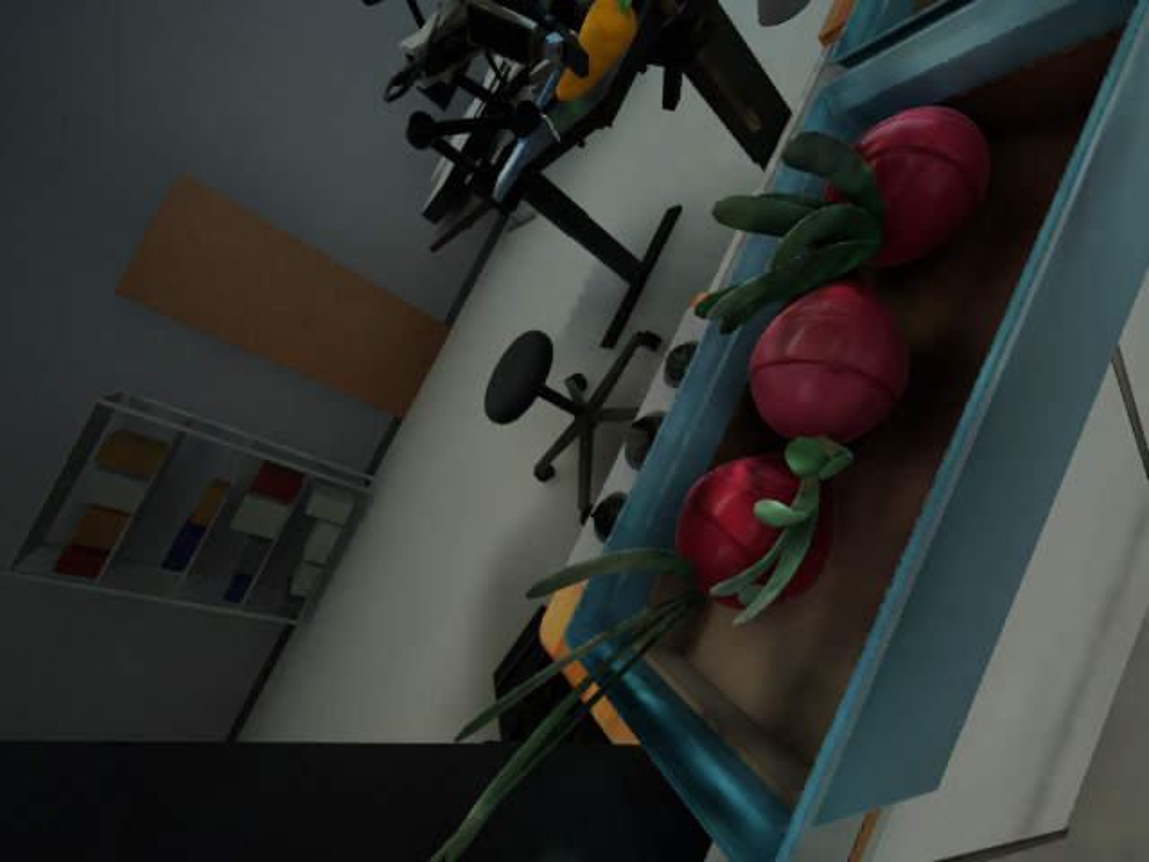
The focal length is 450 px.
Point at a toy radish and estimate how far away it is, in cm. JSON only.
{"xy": [932, 193], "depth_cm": 14.6}
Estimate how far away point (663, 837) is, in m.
0.19
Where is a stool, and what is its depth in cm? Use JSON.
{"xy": [526, 379], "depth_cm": 117.3}
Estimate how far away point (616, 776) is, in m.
0.21
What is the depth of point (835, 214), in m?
0.13
